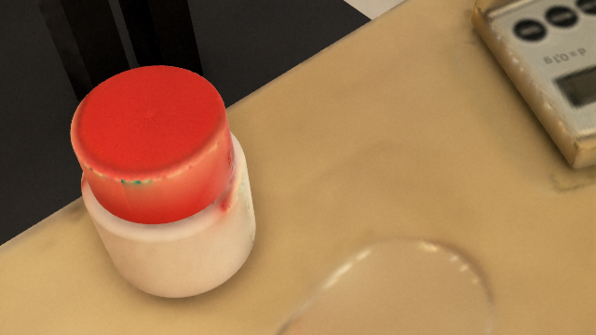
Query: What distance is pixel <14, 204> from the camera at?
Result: Approximately 0.917 m
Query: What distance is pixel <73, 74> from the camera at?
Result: Approximately 0.950 m
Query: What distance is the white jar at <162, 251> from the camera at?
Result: Approximately 0.204 m
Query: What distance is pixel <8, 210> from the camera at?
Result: Approximately 0.912 m
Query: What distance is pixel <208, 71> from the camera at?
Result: Approximately 1.030 m
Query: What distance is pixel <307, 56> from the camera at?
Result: Approximately 1.037 m
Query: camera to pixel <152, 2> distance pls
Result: Approximately 0.889 m
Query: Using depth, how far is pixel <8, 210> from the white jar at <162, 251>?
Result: Approximately 0.770 m
